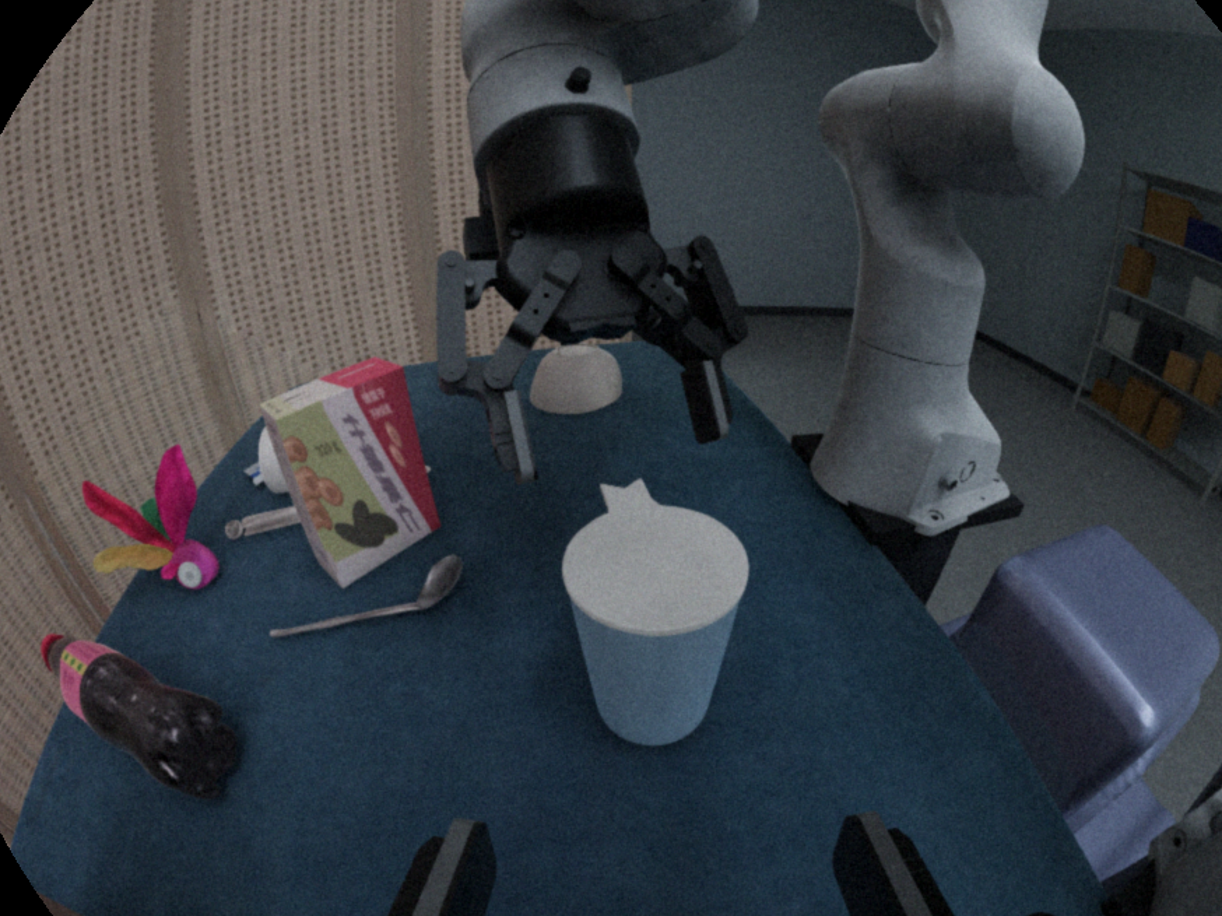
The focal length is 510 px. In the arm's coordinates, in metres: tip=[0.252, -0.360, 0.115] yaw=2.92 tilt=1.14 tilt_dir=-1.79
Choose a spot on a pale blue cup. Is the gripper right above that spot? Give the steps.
Pale blue cup: at (649, 702)
Going straight down, the gripper lands at: (655, 908)
Error right in the picture ≈ -0.003 m
Error up in the picture ≈ 0.087 m
Picture right, in the arm's axes = (cos(yaw), sin(yaw)) = (cos(2.92), sin(2.92)) = (-0.976, 0.220)
Picture up, in the arm's axes = (-sin(yaw), cos(yaw)) = (-0.220, -0.976)
Move = error right × picture right + error up × picture up = -0.003 × (-0.976, 0.220) + 0.087 × (-0.220, -0.976) = (-0.016, -0.086) m
Target = tip + move = (0.252, -0.360) + (-0.016, -0.086) = (0.236, -0.446) m
Length of the move = √((-0.016)² + (-0.086)²) = 0.087 m
Lined up (within 0.02 m)? 0.087 ≥ 0.02, so no
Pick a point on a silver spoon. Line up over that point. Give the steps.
Silver spoon: at (434, 592)
Going straight down, the gripper lands at: (655, 908)
Error right in the picture ≈ -0.149 m
Error up in the picture ≈ 0.187 m
Picture right, in the arm's axes = (cos(yaw), sin(yaw)) = (cos(2.92), sin(2.92)) = (-0.976, 0.220)
Picture up, in the arm's axes = (-sin(yaw), cos(yaw)) = (-0.220, -0.976)
Move = error right × picture right + error up × picture up = -0.149 × (-0.976, 0.220) + 0.187 × (-0.220, -0.976) = (0.104, -0.215) m
Target = tip + move = (0.252, -0.360) + (0.104, -0.215) = (0.356, -0.575) m
Length of the move = √(0.104² + (-0.215)²) = 0.239 m
Lined up to begin with (within 0.02 m)? 0.239 ≥ 0.02, so no
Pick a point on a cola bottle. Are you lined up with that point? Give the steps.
Cola bottle: at (116, 685)
Going straight down, the gripper lands at: (655, 908)
Error right in the picture ≈ -0.326 m
Error up in the picture ≈ 0.033 m
Picture right, in the arm's axes = (cos(yaw), sin(yaw)) = (cos(2.92), sin(2.92)) = (-0.976, 0.220)
Picture up, in the arm's axes = (-sin(yaw), cos(yaw)) = (-0.220, -0.976)
Move = error right × picture right + error up × picture up = -0.326 × (-0.976, 0.220) + 0.033 × (-0.220, -0.976) = (0.311, -0.104) m
Target = tip + move = (0.252, -0.360) + (0.311, -0.104) = (0.563, -0.464) m
Length of the move = √(0.311² + (-0.104)²) = 0.328 m
Lined up (within 0.02 m)? 0.328 ≥ 0.02, so no
